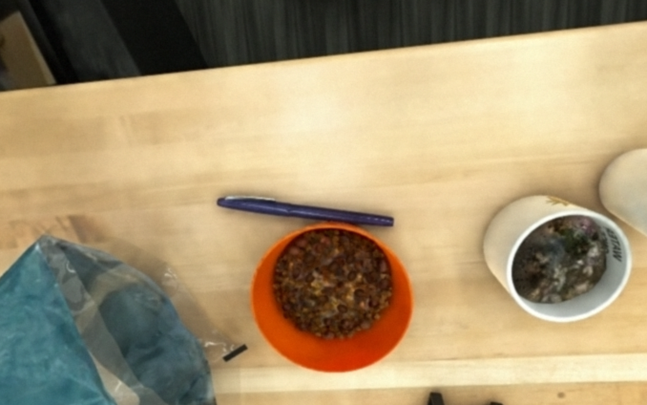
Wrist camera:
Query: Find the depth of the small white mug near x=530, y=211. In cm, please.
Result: 28.4
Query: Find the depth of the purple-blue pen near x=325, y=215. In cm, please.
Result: 31.7
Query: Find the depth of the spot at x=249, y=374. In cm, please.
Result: 37.0
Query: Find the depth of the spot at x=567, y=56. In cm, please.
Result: 29.3
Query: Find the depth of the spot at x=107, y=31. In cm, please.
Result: 82.1
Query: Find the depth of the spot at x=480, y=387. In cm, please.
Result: 35.7
